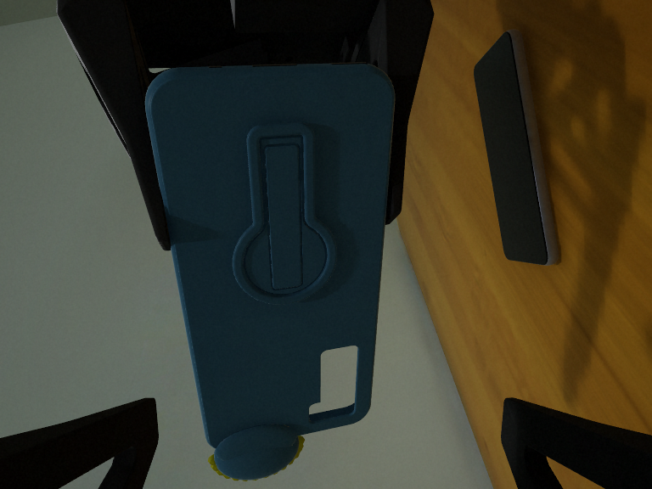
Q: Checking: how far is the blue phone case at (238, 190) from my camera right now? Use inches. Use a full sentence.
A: In this image, the depth of the blue phone case at (238, 190) is roughly 6 inches.
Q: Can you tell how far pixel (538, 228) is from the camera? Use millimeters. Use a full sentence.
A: Pixel (538, 228) appears at a camera distance of 305 millimeters.
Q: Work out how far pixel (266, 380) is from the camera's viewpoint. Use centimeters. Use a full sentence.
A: Pixel (266, 380) is at a depth of 19 centimeters.
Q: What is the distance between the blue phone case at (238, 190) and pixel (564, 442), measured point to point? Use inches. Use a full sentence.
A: The blue phone case at (238, 190) and pixel (564, 442) sit about 4 inches from each other.
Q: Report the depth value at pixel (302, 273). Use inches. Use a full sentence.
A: Pixel (302, 273) has a depth from the camera of 7 inches.
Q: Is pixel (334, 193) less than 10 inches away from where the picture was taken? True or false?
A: true
